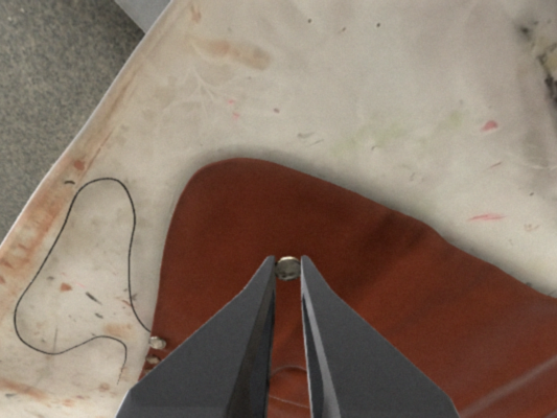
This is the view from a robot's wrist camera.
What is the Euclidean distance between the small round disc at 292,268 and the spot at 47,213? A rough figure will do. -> 0.16 m
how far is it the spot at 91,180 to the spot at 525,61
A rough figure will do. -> 0.23 m
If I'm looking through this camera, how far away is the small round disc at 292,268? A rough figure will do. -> 0.11 m
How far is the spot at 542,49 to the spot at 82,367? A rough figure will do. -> 0.40 m
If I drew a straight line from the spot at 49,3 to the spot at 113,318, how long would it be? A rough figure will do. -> 1.05 m
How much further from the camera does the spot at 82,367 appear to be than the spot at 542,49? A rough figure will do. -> 0.14 m
